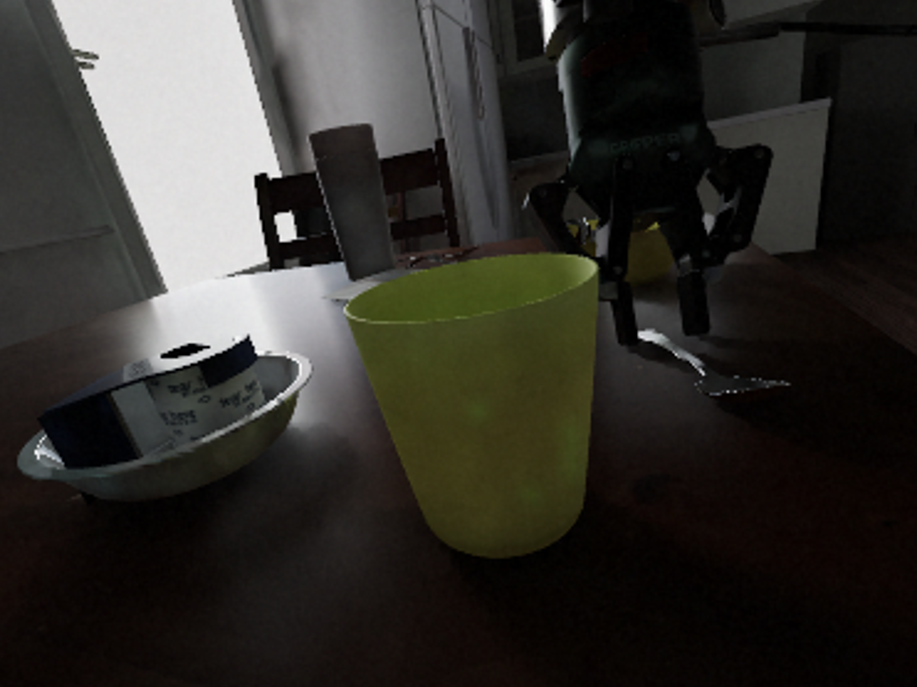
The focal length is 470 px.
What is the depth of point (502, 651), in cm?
12.3
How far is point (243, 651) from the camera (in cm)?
13.7
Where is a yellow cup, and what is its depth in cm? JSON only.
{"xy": [485, 357], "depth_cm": 11.3}
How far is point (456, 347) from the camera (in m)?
0.11
